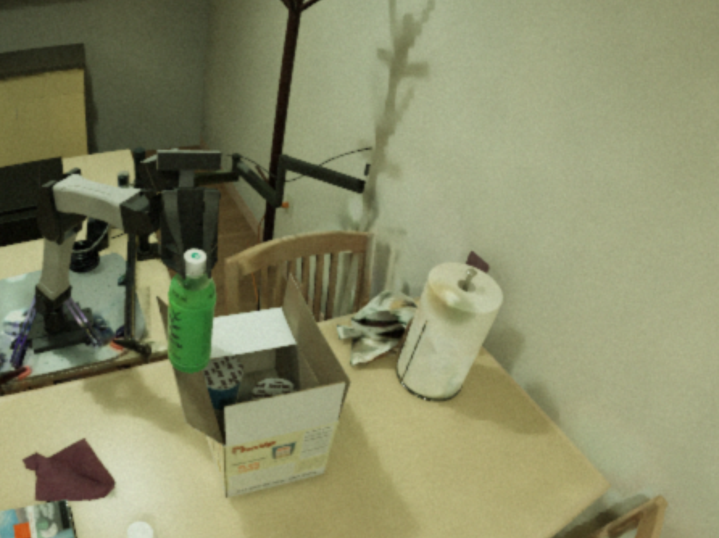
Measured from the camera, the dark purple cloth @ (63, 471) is 76 cm away.
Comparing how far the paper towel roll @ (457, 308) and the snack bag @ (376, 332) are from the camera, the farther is the snack bag.
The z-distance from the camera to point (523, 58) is 108 cm.
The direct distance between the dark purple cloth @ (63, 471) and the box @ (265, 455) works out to 41 cm.
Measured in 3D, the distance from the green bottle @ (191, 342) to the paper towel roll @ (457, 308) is 52 cm.
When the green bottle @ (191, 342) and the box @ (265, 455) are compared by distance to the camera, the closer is the green bottle.
